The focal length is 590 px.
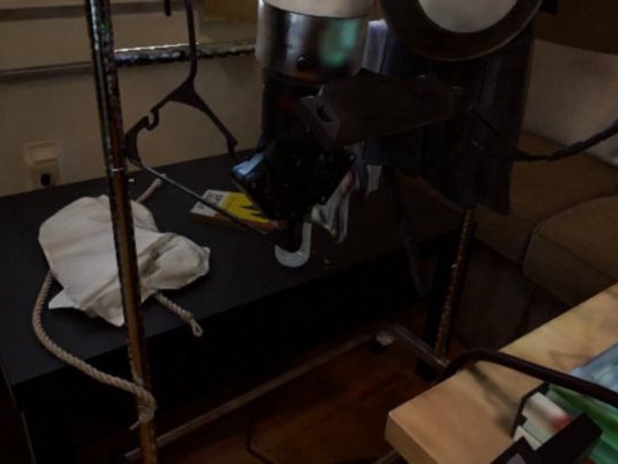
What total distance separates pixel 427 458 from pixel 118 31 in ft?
4.656

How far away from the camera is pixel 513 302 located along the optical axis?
136.5 centimetres

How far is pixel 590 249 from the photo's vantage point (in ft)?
3.800

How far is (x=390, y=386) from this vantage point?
1429 mm

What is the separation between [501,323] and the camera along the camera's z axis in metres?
1.408

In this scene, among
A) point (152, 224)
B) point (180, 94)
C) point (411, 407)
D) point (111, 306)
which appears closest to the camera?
point (411, 407)

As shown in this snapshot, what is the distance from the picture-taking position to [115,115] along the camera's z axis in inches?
24.31

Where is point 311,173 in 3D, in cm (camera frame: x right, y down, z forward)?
(0.2, -5.3, 53.1)

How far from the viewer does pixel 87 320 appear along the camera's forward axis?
0.884 m

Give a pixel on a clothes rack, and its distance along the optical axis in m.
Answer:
(117, 183), 0.653 m

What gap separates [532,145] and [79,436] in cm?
131.6

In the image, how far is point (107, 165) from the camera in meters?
0.643

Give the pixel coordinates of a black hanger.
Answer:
(190, 94)

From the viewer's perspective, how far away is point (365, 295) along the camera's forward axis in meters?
1.372

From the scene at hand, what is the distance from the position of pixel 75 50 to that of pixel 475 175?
1072 millimetres

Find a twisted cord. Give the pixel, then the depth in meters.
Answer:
(91, 370), 0.789 meters

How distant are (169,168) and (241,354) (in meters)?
0.471

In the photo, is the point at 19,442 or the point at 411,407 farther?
the point at 19,442

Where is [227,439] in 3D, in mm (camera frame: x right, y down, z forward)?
(-174, 444, 1269)

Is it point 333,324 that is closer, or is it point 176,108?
point 333,324
